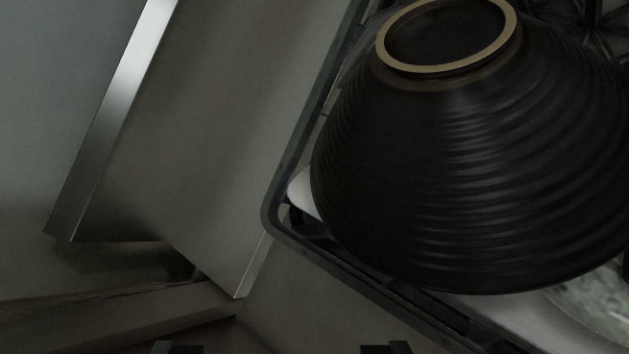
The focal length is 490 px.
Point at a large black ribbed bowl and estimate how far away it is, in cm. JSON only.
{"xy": [537, 142], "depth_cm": 26.1}
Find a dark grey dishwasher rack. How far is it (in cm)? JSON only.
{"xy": [486, 341], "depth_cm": 34.0}
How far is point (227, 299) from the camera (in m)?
0.515
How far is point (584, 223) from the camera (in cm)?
25.8
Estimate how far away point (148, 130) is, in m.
0.495
